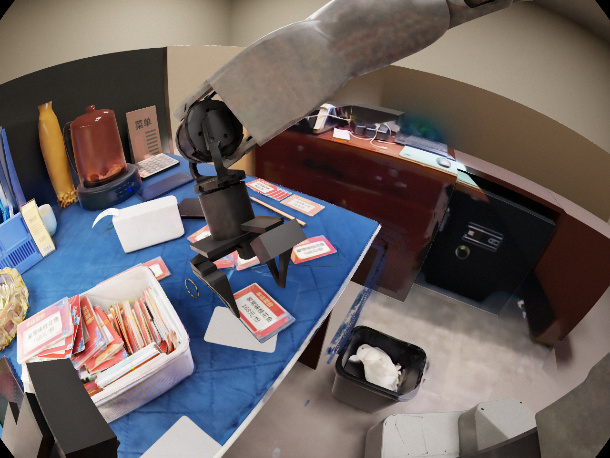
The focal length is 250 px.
The grey rectangular sheet seen at (225, 327) — depth?
Answer:
Close to 312 millimetres.
How much distance separates the camera from the black trash bin seen at (412, 356)?
Answer:
The camera is 773 millimetres from the black trash bin seen at (412, 356).
Relative to the camera, is the kettle seen at (90, 159) nearer than the sleeved price card seen at (252, 314)? Write 1 for yes and 0 for no.
Answer:
0
